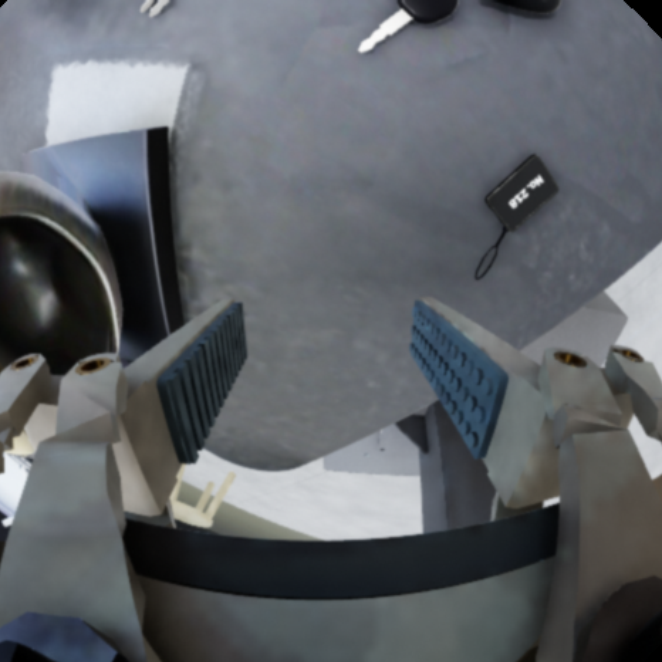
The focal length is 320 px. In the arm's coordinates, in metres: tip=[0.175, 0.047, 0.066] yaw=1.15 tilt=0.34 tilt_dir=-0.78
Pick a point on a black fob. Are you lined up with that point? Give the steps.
Black fob: pixel (421, 13)
Going straight down, the gripper lands at: (344, 228)
Gap right in the picture ≈ 0.038 m
Gap up in the picture ≈ 0.130 m
Picture right, in the arm's axes = (cos(yaw), sin(yaw)) = (cos(1.15), sin(1.15)) = (0.408, 0.913)
Picture up, in the arm's axes = (-sin(yaw), cos(yaw)) = (-0.913, 0.408)
Move = gap right × picture right + gap up × picture up = 0.038 × (0.408, 0.913) + 0.130 × (-0.913, 0.408) = (-0.103, 0.088) m
New position = tip + move = (0.175, 0.047) + (-0.103, 0.088) = (0.072, 0.135) m
Length of the move = √((-0.103)² + 0.088²) = 0.135 m
Lined up (within 0.02 m)? 0.135 ≥ 0.02, so no
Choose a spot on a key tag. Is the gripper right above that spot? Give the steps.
Key tag: pixel (532, 175)
Going straight down, the gripper lands at: (344, 228)
Gap right in the picture ≈ 0.110 m
Gap up in the picture ≈ 0.048 m
Picture right, in the arm's axes = (cos(yaw), sin(yaw)) = (cos(1.15), sin(1.15)) = (0.408, 0.913)
Picture up, in the arm's axes = (-sin(yaw), cos(yaw)) = (-0.913, 0.408)
Move = gap right × picture right + gap up × picture up = 0.110 × (0.408, 0.913) + 0.048 × (-0.913, 0.408) = (0.001, 0.120) m
New position = tip + move = (0.175, 0.047) + (0.001, 0.120) = (0.176, 0.167) m
Length of the move = √(0.001² + 0.120²) = 0.120 m
Lined up (within 0.02 m)? 0.120 ≥ 0.02, so no
